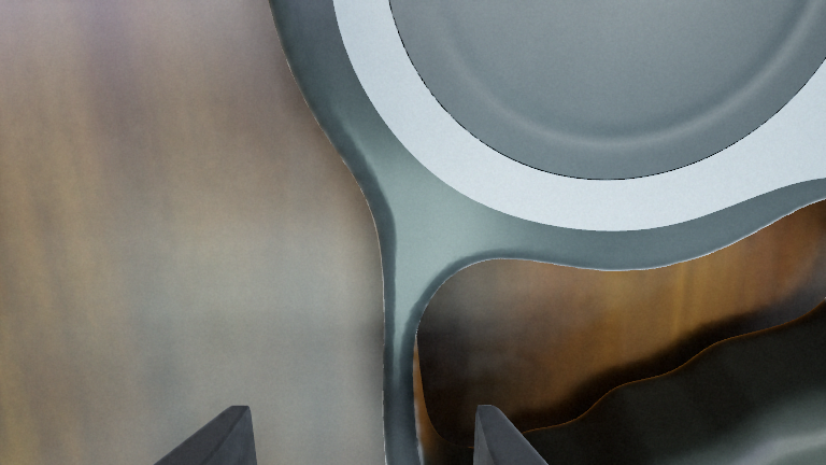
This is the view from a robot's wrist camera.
Tell me whether the spot at pixel (147,223) is left or right of the end effector.
=> left
Where does the spot at pixel (129,419) sit, left or right, with respect to the gripper?
=> left
Find how much the spot at pixel (122,30) is above or below the end effector axis, per the wrist camera. (Unit: cm) Number only. Count up as positive.
=> +5.3
How far ahead along the tool axis is the spot at pixel (122,30) from the TCP in cm? Number only.
=> 4.2
I need to center on the spot at pixel (122,30). Shift left or right?
=> left
Would the spot at pixel (129,419) remain out ahead of the end effector after it moves 1cm forward?
=> yes
